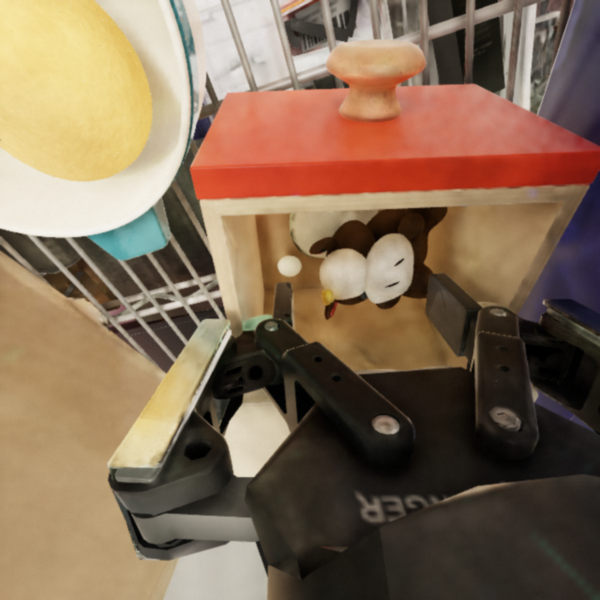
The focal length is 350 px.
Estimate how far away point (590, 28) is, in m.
0.136
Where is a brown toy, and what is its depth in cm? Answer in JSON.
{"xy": [382, 263], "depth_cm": 14.8}
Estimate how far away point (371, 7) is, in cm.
14.7
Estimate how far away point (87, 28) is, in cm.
10.9
